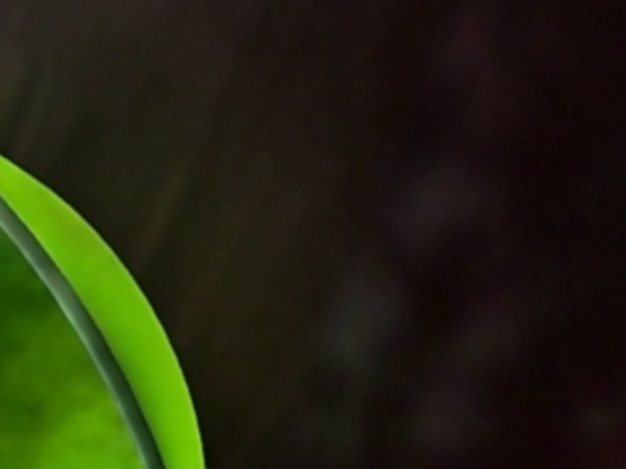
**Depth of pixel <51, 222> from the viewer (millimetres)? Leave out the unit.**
84

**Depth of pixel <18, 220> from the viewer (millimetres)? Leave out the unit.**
70

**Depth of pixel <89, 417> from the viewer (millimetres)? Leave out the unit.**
133

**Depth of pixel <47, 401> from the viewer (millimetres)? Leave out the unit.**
136

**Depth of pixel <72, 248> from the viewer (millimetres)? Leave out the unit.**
84

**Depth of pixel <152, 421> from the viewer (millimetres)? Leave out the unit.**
77

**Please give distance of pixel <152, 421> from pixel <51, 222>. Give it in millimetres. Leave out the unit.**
24

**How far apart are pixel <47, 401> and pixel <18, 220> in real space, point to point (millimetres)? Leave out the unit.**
74

